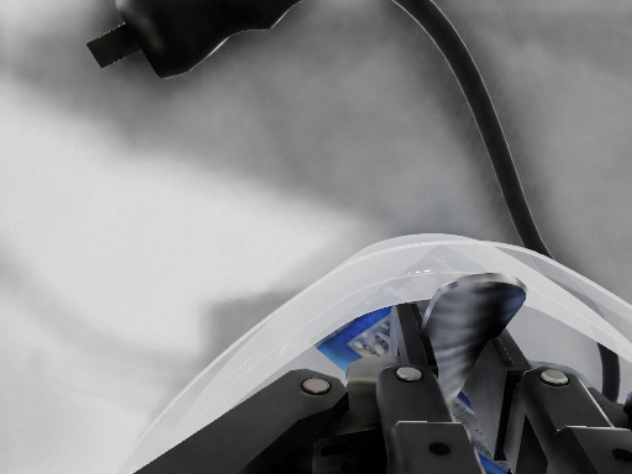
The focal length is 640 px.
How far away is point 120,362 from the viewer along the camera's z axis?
20.3 centimetres

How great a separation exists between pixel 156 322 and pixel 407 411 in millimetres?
107

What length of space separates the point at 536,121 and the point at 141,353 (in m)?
0.135

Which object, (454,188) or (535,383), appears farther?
(454,188)

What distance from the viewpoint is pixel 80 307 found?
0.632 feet

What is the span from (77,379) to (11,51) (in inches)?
4.14

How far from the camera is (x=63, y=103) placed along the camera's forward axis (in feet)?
0.527

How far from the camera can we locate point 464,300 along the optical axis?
0.415 ft

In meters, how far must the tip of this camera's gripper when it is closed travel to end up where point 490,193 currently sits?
0.041

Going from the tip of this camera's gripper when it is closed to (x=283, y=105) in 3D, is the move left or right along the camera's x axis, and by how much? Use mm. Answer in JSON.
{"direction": "left", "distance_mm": 40}

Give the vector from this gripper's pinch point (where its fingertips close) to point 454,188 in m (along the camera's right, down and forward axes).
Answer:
(0.005, -0.039, 0.001)

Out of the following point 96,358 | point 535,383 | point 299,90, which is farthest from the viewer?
point 96,358

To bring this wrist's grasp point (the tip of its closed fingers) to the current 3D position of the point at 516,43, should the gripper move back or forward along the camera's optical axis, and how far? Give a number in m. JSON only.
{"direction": "back", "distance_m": 0.018}

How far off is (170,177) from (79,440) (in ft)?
0.357

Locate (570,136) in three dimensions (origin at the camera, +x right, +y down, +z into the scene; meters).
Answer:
(0.064, -0.025, 0.161)

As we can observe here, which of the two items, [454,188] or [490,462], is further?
[490,462]

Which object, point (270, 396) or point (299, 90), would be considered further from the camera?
point (299, 90)

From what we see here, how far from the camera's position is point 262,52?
0.153m

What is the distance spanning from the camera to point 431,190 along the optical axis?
17.0cm

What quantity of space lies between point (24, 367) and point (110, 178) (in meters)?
0.077

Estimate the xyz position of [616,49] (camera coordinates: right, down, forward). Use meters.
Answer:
(0.071, -0.044, 0.151)

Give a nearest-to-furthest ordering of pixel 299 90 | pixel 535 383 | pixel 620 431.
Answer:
pixel 620 431, pixel 535 383, pixel 299 90

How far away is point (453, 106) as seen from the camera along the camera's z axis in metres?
0.158

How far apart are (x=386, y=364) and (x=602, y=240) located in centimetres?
7.9

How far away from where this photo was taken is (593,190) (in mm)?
169

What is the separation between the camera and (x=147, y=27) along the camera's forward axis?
133 millimetres

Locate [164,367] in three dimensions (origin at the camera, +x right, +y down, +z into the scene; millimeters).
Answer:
(-48, 41, 203)
